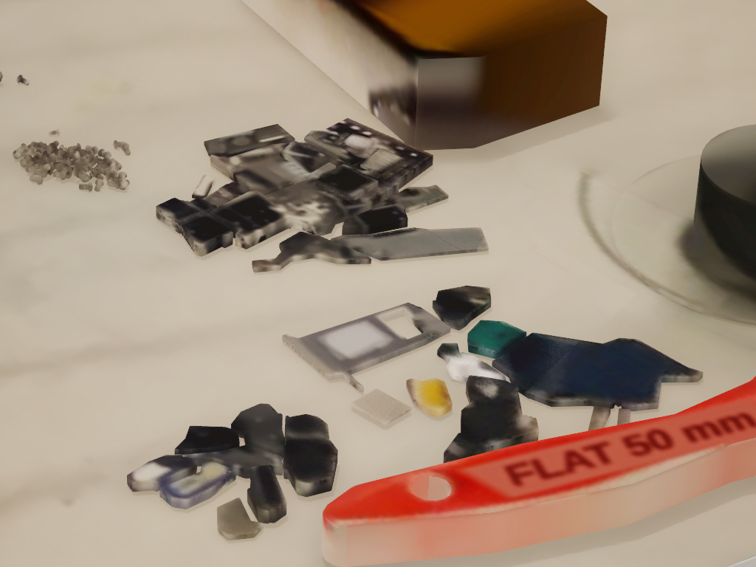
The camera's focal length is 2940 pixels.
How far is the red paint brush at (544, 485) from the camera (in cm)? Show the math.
Actual span ≈ 2.3 cm
Opposite edges: (532, 441), (559, 539)
Span in the image = √((559 − 532)² + (539 − 441)²) = 102 px
Depth = focal length × actual span ÷ span in the image = 2940 × 2.3 ÷ 102 = 66.3 cm
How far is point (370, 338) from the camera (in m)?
0.695
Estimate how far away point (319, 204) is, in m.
0.741
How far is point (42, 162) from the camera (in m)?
0.753
